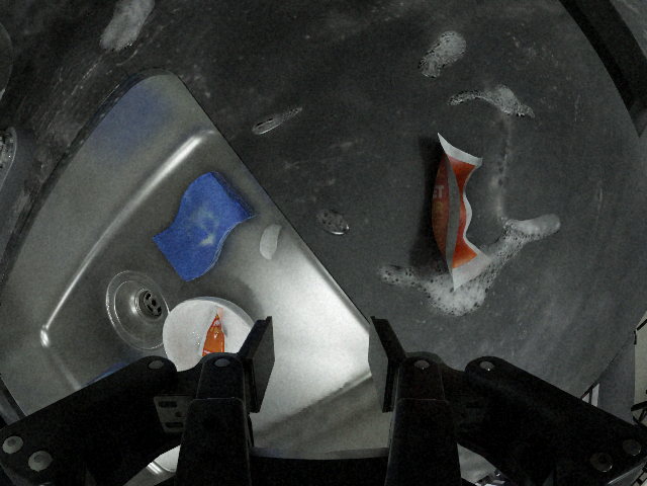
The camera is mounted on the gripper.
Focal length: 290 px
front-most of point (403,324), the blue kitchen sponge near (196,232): point (403,324)
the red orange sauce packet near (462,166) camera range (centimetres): 15.5
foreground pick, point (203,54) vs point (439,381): point (439,381)
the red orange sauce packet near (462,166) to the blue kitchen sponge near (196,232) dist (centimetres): 26.4
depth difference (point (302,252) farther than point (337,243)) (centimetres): 14.8
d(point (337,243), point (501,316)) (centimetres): 12.9
